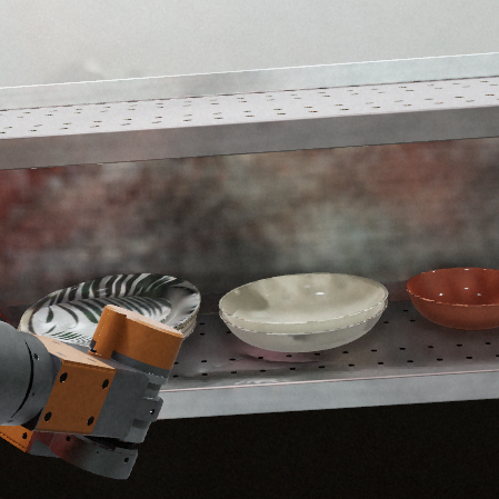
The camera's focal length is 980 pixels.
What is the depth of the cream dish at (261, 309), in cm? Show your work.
True size: about 21.6 cm
Edges: (219, 303), (383, 303)
Size in the image = 383 - 219 = 164 px
Depth = focal length * true size / size in the image = 980 * 21.6 / 164 = 129.1 cm
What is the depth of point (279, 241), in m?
1.42
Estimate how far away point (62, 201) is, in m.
1.40
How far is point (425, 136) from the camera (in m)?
1.10
